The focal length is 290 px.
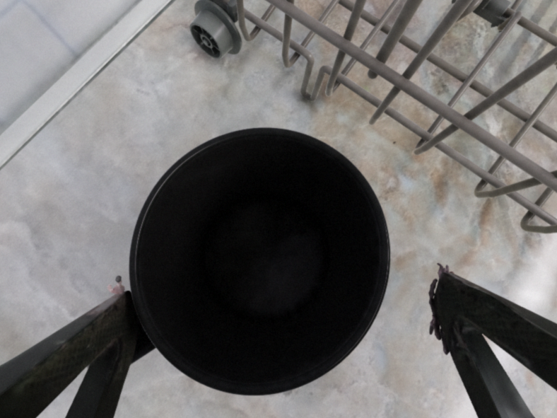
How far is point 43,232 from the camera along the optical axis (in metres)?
0.185

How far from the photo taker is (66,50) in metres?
0.223

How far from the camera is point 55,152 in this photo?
194 mm

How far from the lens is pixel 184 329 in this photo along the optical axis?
103 millimetres

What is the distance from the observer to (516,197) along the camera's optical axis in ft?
0.510

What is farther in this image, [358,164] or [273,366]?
[358,164]

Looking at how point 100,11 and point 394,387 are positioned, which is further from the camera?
point 100,11

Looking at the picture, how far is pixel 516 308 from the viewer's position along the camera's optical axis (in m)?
0.070

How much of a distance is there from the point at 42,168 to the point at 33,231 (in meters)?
0.042

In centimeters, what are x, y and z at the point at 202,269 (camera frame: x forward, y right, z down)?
(17.0, -4.4, 3.5)

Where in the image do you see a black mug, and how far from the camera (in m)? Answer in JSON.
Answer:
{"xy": [305, 228], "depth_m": 0.180}

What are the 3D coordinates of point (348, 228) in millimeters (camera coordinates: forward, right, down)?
(127, 30, 8)

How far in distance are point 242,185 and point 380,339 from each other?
0.405 feet

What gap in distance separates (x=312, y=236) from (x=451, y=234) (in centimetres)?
9.2

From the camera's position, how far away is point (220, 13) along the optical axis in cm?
17.1

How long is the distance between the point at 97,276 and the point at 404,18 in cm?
20.4

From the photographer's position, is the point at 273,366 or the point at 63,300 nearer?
the point at 273,366

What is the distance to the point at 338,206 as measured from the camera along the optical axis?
5.05 inches
